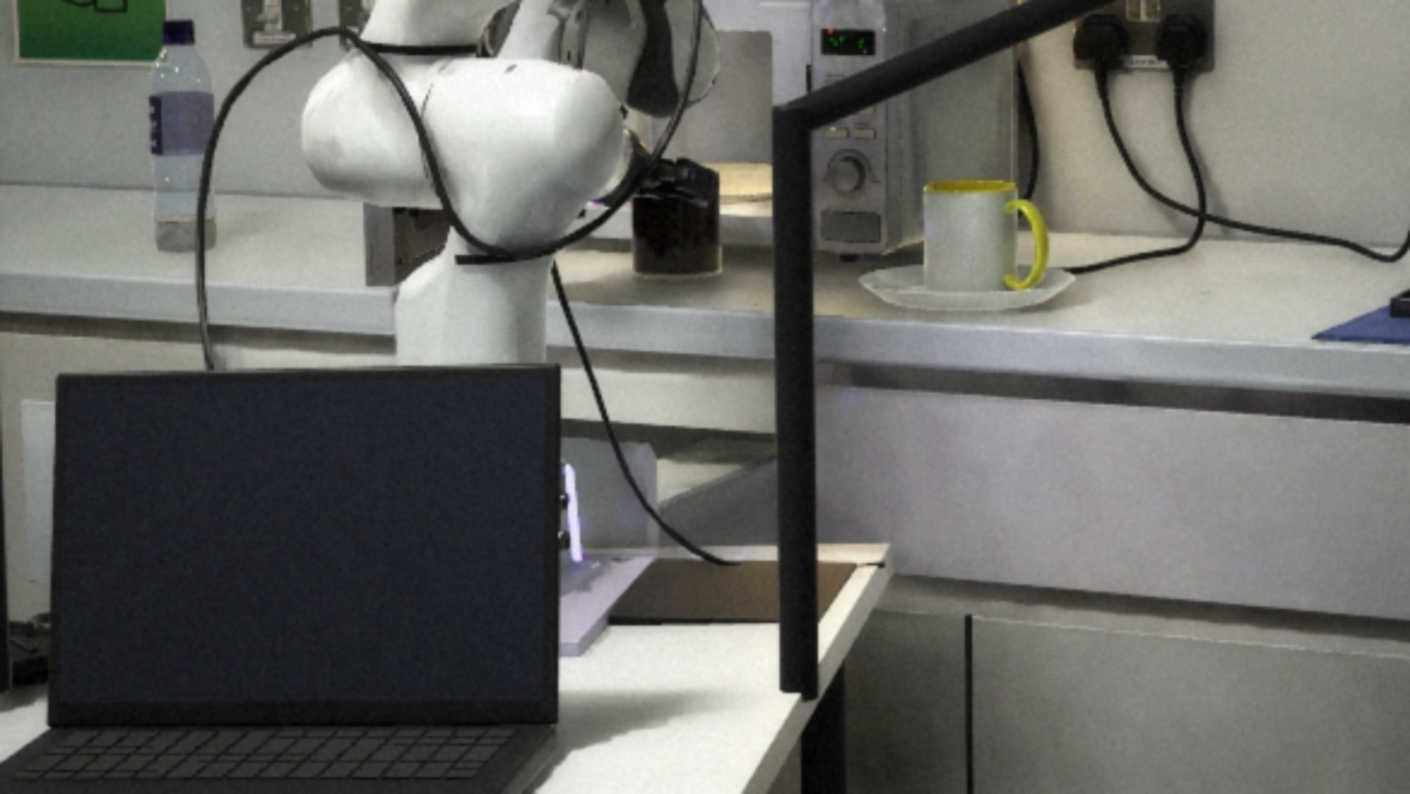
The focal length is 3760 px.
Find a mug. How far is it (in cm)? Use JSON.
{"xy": [966, 249], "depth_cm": 321.6}
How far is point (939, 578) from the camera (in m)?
3.197
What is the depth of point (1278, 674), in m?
3.056
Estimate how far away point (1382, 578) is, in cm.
301.0
